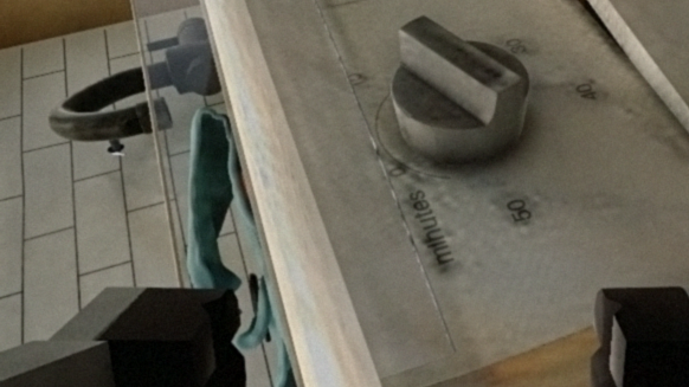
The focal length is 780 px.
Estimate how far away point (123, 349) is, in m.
0.079
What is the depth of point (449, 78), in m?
0.214
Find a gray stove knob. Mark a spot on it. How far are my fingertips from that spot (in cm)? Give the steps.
Where the fingertips would meet: pixel (417, 336), depth ≈ 9.9 cm
Gray stove knob: pixel (442, 101), depth ≈ 21.6 cm
Ahead = object depth - fingertip depth = 21.6 - 9.9 = 11.7 cm
Right of the fingertips ≈ 0.1 cm
Down from the fingertips ≈ -5.3 cm
Straight-line distance = √(ahead² + right² + down²) = √(11.7² + 0.1² + (-5.3)²) = 12.8 cm
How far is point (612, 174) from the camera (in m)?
0.216
